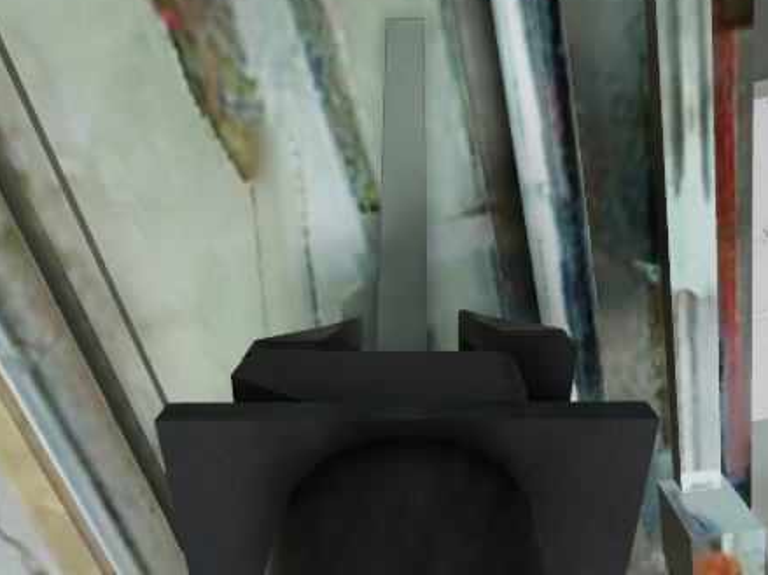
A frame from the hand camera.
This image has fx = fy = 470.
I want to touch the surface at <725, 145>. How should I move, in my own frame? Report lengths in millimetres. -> Right 143 mm, up 72 mm, forward 40 mm.
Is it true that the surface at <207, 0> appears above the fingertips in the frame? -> Yes.
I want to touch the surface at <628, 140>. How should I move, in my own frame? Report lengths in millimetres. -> Right 95 mm, up 75 mm, forward 29 mm.
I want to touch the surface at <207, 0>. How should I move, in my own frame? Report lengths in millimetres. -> Left 83 mm, up 130 mm, forward 37 mm.
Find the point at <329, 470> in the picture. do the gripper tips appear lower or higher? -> Higher.
